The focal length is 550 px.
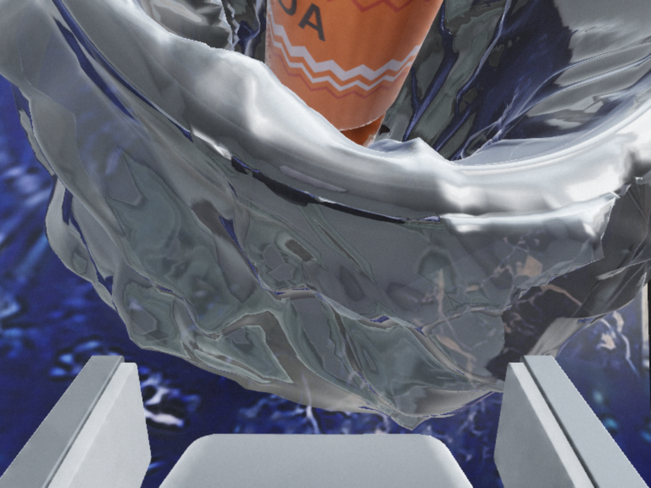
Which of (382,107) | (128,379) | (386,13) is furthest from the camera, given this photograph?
(382,107)

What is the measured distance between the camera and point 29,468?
88mm

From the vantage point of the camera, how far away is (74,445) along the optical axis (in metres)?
0.093

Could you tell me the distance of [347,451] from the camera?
44mm

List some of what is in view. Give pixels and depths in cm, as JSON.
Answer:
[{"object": "waste bin", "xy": [292, 196], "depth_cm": 12.1}]

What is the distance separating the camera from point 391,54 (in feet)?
0.664

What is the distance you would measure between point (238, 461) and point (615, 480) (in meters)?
0.070

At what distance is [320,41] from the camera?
0.642 ft

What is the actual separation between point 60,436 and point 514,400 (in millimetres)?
86

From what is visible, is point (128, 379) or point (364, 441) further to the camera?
point (128, 379)

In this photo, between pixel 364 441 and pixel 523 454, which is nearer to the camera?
pixel 364 441

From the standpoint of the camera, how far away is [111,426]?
0.336ft

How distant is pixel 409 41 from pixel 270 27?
0.056 meters

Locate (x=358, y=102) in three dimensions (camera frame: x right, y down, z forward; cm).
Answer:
(1.4, -6.0, 23.1)

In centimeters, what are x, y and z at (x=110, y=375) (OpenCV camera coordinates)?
(-4.3, 2.6, 11.0)

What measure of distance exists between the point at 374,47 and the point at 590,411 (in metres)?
0.141

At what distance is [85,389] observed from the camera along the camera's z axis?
10.6 cm

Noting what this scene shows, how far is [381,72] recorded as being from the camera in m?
0.212
